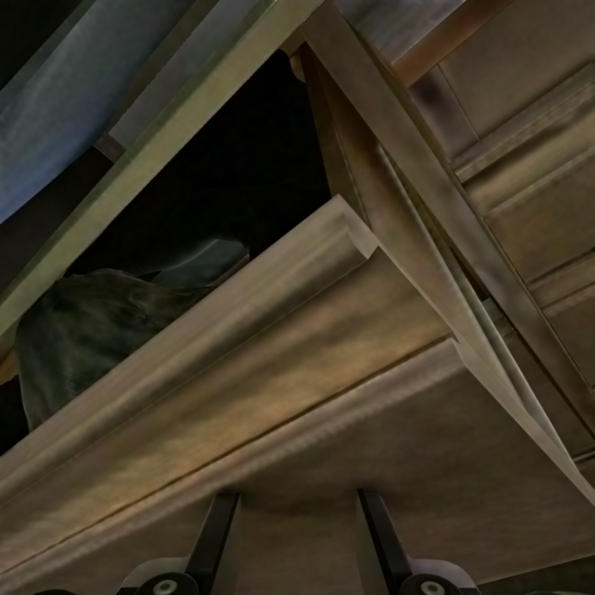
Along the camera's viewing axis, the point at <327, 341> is 3.9 inches out.
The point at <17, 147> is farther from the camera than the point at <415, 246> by 14.4 inches.
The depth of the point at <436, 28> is 7.1 inches.
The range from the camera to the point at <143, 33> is 29.7 inches.
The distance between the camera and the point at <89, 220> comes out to 9.7 inches.
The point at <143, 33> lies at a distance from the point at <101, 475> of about 33.6 inches.
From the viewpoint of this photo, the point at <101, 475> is 5.4 inches away.
